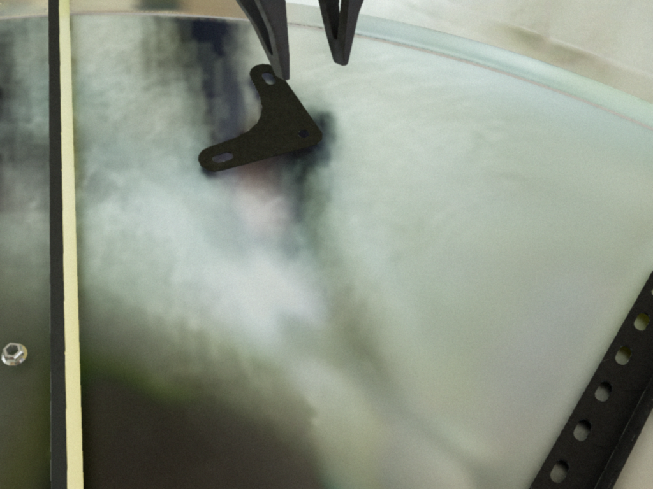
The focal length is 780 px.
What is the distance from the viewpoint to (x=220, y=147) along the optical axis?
17.46 inches

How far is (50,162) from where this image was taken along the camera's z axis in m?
0.40

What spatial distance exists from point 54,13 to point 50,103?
7.6 cm

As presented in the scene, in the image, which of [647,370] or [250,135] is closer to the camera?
[647,370]

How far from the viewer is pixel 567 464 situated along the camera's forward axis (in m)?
0.35

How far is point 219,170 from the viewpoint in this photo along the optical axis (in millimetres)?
434

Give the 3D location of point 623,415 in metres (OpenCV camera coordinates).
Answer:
(0.140, 0.081, 0.367)

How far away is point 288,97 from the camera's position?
472 mm

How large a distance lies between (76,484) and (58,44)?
0.26 m

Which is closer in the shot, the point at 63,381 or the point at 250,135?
the point at 63,381

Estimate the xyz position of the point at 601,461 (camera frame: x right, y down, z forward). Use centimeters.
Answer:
(12.4, 9.8, 35.2)

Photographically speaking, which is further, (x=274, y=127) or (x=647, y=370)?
(x=274, y=127)

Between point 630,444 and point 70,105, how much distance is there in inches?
13.49

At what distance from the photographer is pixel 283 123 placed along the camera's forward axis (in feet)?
1.51

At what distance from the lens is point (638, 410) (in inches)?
14.48

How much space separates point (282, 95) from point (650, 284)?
235 mm

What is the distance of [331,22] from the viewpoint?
0.46 m

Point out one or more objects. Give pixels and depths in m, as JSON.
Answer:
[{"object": "black corner bracket", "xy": [273, 141], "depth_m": 0.450}, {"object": "silver nut", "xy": [13, 362], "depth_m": 0.355}]
